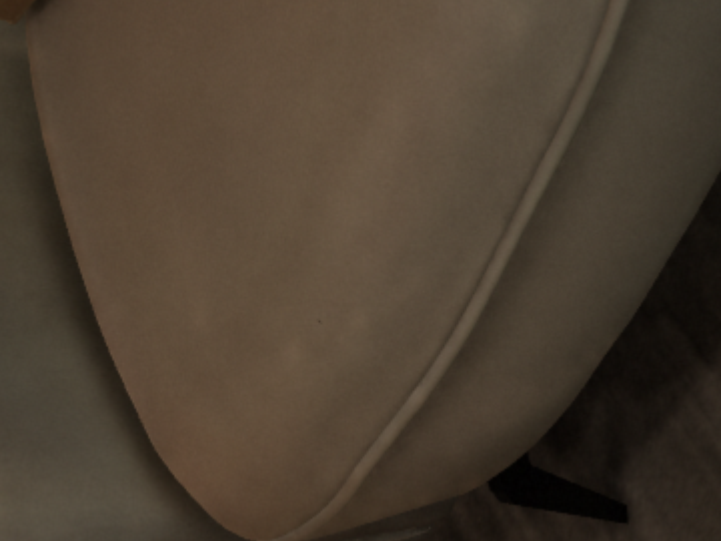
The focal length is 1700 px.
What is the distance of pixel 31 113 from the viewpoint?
1.418m

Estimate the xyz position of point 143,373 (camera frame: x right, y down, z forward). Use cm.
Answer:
(-14.4, 6.8, 112.7)

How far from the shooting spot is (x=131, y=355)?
3.759ft

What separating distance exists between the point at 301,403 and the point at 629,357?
0.423 metres

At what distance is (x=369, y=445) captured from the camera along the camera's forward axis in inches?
41.58

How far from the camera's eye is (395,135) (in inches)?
35.92

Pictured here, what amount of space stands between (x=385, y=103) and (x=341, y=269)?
0.107m

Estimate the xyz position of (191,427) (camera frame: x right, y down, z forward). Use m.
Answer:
(-0.107, 0.099, 1.076)

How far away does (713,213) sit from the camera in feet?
4.208

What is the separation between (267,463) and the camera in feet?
3.472

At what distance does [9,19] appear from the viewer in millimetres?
1307

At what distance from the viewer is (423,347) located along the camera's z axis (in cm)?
99.9

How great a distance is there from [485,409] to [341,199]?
0.714ft

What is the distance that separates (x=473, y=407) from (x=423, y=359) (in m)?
0.087

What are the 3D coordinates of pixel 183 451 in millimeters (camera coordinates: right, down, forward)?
(-114, 116, 1100)

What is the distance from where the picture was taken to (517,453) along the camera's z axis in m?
1.197
